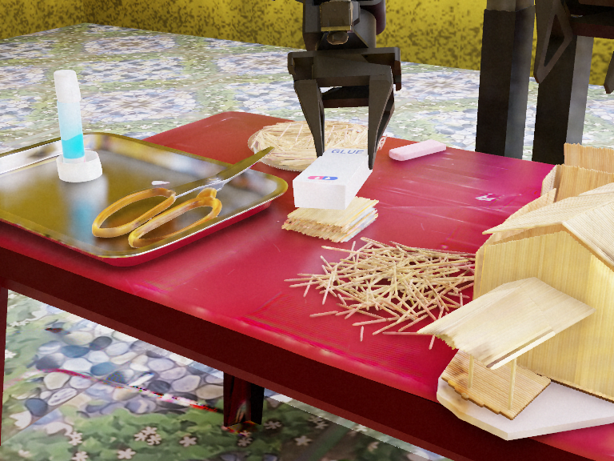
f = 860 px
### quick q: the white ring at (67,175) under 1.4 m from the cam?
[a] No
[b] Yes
b

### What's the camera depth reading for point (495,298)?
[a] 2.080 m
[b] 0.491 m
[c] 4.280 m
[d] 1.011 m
b

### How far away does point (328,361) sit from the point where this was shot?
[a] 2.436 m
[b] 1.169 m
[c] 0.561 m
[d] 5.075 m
c

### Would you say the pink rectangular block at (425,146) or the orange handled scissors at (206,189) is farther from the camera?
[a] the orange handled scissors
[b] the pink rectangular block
b

